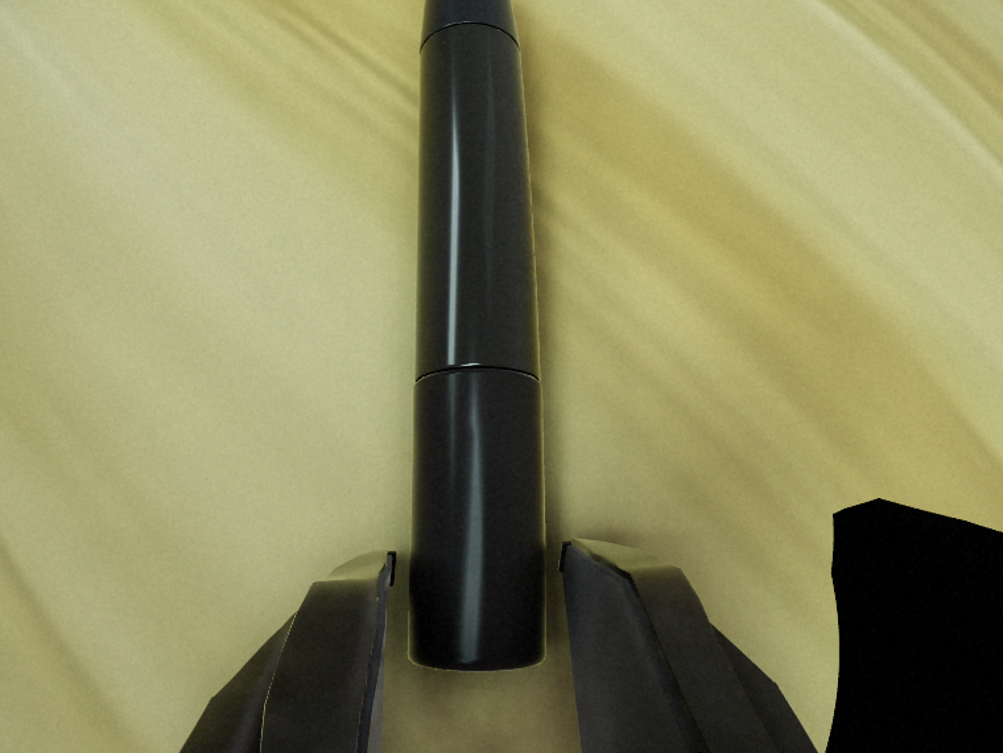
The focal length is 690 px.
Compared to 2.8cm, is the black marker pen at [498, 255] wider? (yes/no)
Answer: no
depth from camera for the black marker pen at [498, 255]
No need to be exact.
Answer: 9cm
